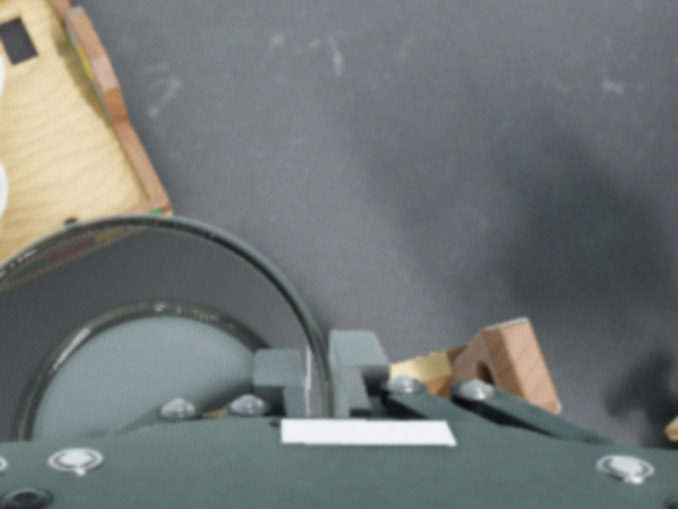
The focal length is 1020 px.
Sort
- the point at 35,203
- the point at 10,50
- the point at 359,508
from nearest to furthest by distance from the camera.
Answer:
the point at 359,508
the point at 35,203
the point at 10,50

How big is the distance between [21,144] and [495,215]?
0.17 meters

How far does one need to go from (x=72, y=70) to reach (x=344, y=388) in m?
0.25

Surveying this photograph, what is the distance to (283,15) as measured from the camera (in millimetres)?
383

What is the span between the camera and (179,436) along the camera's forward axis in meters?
0.12

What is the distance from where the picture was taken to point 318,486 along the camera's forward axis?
106 mm

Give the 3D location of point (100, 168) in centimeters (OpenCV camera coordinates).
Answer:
(-8.3, -3.0, 35.0)

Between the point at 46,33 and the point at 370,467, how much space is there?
29.6 centimetres

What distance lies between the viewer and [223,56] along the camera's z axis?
14.77 inches

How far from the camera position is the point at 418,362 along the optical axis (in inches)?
9.41

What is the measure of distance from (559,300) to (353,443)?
0.811 ft

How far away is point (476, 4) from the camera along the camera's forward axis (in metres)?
0.39

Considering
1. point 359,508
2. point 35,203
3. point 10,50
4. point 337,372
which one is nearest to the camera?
point 359,508

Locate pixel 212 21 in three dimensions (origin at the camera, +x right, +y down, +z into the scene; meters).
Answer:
(-0.048, -0.088, 0.380)

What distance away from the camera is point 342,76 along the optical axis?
1.235ft

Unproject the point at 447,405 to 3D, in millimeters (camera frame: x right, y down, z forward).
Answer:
(15, 21, 142)

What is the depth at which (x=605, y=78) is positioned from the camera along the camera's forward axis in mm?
386

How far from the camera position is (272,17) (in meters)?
0.38

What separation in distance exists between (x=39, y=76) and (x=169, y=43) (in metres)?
0.05

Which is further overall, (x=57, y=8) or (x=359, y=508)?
(x=57, y=8)

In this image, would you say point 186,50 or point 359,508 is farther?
point 186,50
